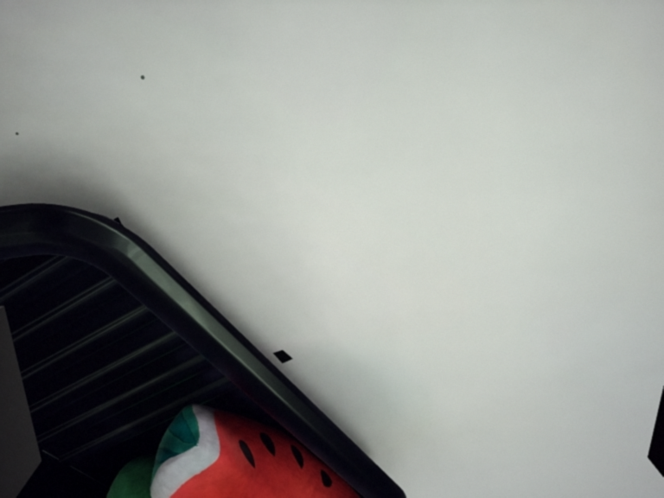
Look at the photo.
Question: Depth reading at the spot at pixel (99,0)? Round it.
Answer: about 14 centimeters

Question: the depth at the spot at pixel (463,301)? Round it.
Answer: about 22 centimeters

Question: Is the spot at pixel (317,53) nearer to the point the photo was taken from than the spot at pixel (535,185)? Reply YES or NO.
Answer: YES

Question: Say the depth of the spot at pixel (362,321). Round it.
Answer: about 22 centimeters

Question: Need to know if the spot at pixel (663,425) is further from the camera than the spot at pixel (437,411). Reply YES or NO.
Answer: NO

